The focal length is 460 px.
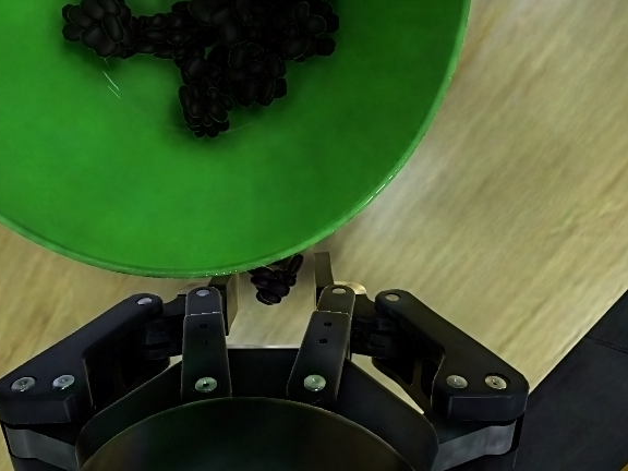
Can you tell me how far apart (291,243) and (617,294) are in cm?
17.9

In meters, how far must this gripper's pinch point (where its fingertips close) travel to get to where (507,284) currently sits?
0.110

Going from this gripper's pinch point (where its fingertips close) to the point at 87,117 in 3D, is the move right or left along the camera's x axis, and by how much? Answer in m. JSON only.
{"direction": "left", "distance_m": 0.067}

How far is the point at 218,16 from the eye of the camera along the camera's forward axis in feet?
0.529

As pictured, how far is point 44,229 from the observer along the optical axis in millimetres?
135

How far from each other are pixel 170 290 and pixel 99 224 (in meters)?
0.077

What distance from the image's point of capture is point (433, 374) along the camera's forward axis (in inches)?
5.76

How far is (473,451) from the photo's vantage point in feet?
0.385

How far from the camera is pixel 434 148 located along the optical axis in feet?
0.660

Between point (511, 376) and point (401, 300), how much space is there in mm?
45

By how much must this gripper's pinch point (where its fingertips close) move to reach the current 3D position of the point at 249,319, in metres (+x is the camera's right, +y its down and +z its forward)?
(-0.014, 0.023, 0.013)

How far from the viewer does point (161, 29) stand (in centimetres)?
16.7

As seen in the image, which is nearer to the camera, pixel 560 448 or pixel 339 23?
pixel 339 23

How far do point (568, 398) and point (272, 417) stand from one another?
56.90 inches

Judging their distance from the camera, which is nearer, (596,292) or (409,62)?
(409,62)

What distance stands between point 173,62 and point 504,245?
164mm

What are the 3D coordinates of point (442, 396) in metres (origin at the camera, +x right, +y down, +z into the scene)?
(0.032, 0.040, 0.116)

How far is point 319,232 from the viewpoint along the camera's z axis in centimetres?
13.6

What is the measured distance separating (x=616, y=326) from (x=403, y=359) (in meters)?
1.287

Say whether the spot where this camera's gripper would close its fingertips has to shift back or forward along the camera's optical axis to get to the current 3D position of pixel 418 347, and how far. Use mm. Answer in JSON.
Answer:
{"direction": "back", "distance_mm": 68}

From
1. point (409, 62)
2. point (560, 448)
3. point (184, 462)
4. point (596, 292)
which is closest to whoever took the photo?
point (184, 462)

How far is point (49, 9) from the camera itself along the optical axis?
162 millimetres

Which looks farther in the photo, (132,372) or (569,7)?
(569,7)

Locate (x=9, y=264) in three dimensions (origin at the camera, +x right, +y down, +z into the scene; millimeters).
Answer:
(-140, 13, 209)

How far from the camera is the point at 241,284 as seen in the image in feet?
0.715

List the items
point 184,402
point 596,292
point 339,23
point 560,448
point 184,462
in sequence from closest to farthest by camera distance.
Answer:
point 184,462 → point 184,402 → point 339,23 → point 596,292 → point 560,448

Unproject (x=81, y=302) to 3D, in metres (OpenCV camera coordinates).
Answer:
(-0.111, 0.032, 0.217)
